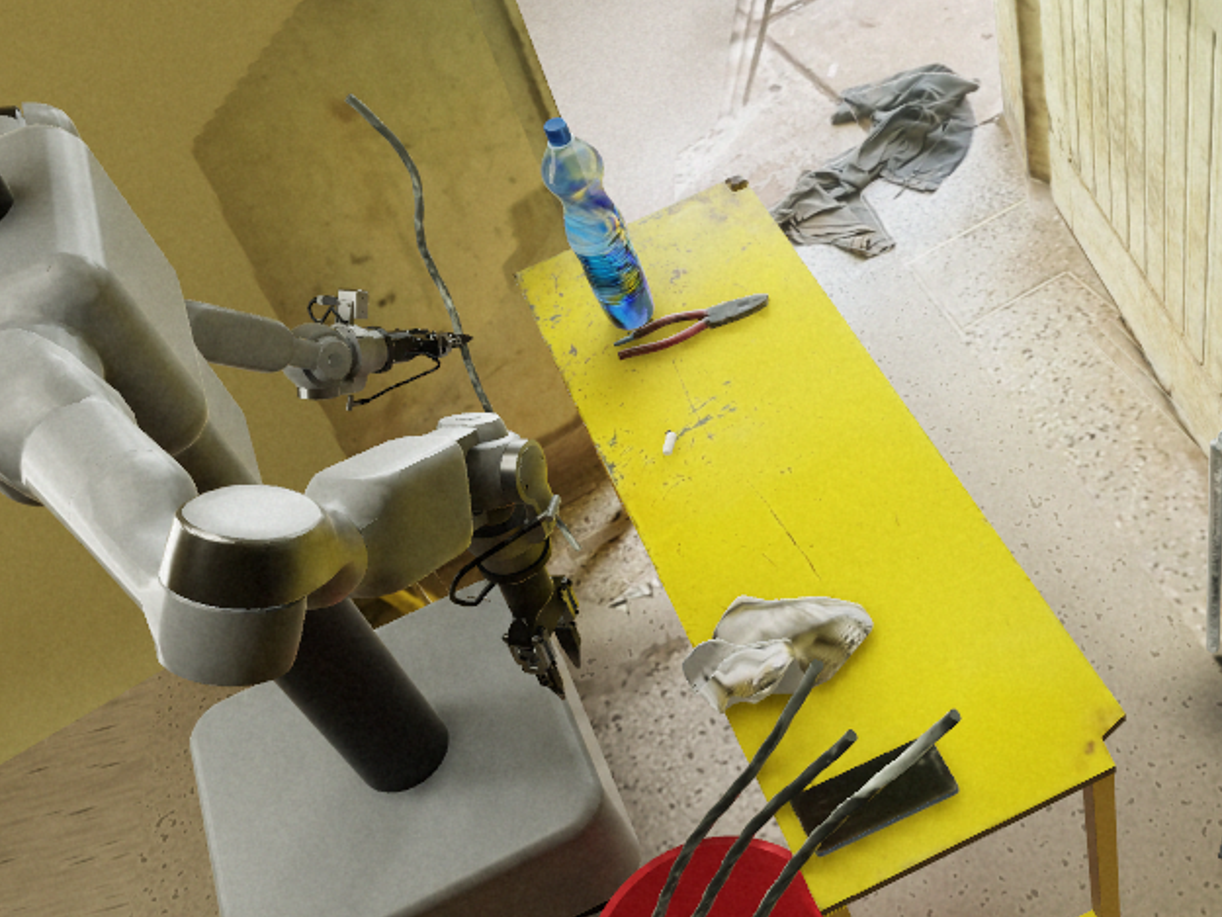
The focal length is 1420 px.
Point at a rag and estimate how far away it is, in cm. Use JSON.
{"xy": [765, 665], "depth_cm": 148.8}
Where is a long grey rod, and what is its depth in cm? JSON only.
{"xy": [743, 785], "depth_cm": 146.7}
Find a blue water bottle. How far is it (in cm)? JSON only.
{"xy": [620, 276], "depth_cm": 185.3}
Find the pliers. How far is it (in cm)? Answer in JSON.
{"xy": [710, 315], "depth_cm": 190.1}
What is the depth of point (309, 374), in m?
1.977
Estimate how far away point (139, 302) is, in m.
1.238
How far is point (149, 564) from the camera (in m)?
0.937
